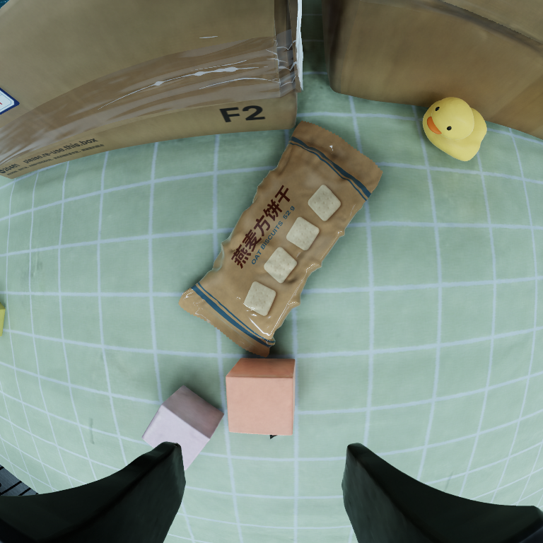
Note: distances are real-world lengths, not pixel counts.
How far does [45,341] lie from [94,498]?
22.2cm

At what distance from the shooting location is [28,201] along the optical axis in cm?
19.5

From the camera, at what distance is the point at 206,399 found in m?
0.17

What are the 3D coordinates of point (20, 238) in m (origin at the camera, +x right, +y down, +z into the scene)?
(-0.246, -0.032, 0.196)

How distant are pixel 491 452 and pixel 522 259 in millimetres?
159

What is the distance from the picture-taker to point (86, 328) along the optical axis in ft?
0.60

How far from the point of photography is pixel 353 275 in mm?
165

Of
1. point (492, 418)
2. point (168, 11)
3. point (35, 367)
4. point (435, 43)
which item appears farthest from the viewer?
point (35, 367)

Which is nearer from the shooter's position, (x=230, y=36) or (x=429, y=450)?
(x=230, y=36)

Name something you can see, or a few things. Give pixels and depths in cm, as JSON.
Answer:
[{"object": "brown wrapped biscuit snack", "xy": [302, 177], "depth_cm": 15.1}, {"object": "pink cube block", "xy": [181, 424], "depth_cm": 13.8}, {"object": "yellow rubber duck", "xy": [452, 115], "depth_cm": 12.2}, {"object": "orange cube block", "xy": [272, 391], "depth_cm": 13.3}]

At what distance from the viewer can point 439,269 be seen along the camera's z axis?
0.16 metres

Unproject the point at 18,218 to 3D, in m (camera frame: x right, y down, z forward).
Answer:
(-0.255, -0.054, 0.197)

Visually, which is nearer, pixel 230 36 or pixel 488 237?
pixel 230 36

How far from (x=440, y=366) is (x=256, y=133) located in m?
0.20

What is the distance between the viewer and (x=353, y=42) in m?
0.11

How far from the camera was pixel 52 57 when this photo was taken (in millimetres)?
69

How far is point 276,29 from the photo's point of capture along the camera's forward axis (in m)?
0.08

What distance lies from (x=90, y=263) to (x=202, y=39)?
0.17 m
